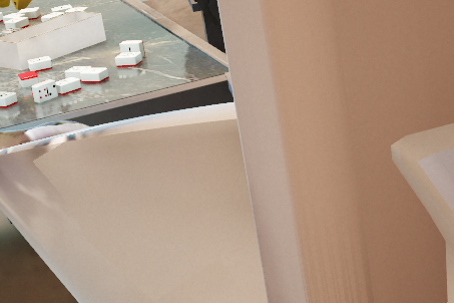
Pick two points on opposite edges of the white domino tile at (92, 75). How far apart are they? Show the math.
Physical size ≈ 3.5 cm
Endpoints: (81, 75), (108, 75)
Apparent size = 108 − 81 = 27 px
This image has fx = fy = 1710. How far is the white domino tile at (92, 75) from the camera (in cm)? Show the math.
Distance = focal length × physical size / apparent size = 1710 × 3.5 / 27 = 221.7 cm
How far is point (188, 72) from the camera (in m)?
2.121
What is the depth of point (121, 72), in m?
2.171
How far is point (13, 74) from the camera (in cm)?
224.6
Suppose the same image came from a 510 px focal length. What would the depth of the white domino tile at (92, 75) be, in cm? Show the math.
Distance = focal length × physical size / apparent size = 510 × 3.5 / 27 = 66.1 cm
